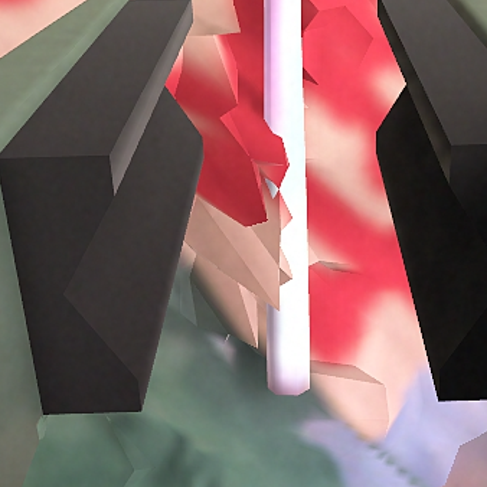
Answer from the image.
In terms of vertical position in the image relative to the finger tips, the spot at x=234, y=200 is further down.
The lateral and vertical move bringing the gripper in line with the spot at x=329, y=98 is 7 millimetres to the right and 15 millimetres down.
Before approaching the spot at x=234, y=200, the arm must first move 9 millimetres to the left and 28 millimetres down.
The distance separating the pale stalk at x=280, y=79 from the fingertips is 31 millimetres.
